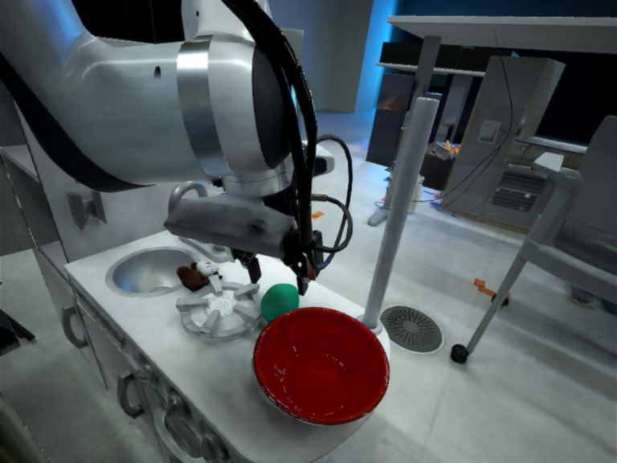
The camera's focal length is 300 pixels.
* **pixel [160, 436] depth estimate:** 43.2 cm
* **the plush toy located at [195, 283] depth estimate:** 51.7 cm
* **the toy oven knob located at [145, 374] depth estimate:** 44.2 cm
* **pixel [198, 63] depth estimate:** 18.3 cm
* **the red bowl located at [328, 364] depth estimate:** 40.1 cm
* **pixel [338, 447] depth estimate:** 34.1 cm
